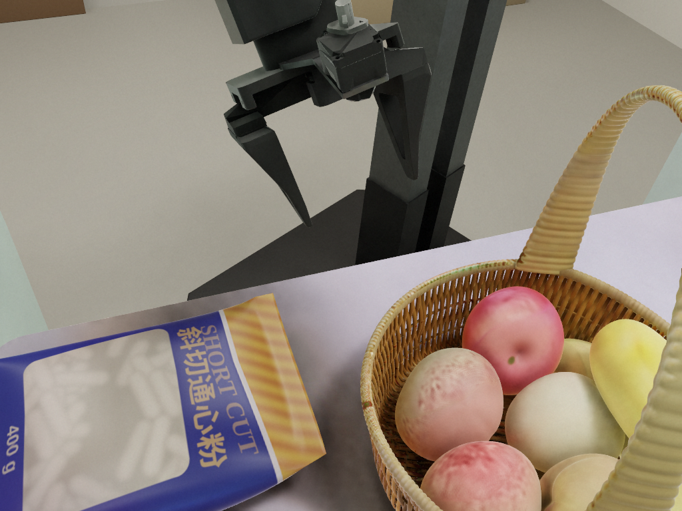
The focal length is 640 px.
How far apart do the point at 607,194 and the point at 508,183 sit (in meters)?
0.306

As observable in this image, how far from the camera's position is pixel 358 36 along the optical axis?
0.296 meters

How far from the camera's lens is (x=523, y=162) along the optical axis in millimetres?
2034

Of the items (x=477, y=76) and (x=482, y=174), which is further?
(x=482, y=174)

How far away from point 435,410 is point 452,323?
0.122 metres

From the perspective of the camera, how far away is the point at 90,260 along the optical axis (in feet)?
5.213

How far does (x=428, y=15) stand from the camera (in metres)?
0.738

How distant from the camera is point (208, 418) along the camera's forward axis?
422 millimetres

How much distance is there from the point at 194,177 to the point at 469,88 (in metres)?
1.151

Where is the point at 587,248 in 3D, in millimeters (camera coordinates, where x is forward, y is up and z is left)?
(656, 7, -254)

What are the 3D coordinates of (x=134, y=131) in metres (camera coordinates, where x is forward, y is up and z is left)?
(1.988, 0.389, 0.645)

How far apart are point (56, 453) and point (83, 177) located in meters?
1.555

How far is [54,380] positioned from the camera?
43.6 centimetres

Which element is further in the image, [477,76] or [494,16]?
[477,76]

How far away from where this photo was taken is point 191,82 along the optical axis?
2218 millimetres

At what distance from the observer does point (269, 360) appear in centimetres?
46.7

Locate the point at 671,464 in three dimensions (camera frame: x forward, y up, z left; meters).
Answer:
(0.254, -0.084, -0.132)

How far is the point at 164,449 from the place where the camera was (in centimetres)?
40.6

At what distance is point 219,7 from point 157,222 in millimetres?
1387

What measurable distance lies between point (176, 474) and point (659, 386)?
287 mm

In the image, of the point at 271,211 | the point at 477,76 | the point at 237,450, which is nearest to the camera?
the point at 237,450

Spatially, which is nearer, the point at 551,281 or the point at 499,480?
the point at 499,480

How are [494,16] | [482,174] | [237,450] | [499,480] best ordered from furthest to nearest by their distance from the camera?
[482,174] > [494,16] > [237,450] > [499,480]
